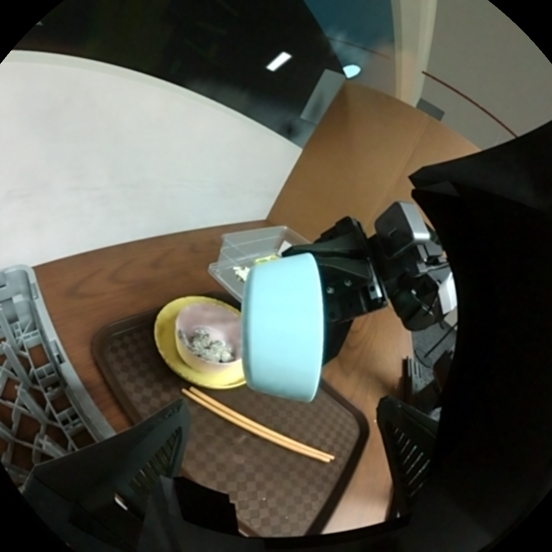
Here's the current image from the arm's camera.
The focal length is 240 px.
| distance from camera to the light blue bowl at (290, 334) | 13.4 centimeters |
| direct distance the grey dishwasher rack at (21, 279)–the spot at (195, 174) | 46.9 centimeters |
| the grey dishwasher rack at (21, 279) observed depth | 18.1 centimeters |
| measured depth of the spot at (195, 174) | 55.1 centimeters |
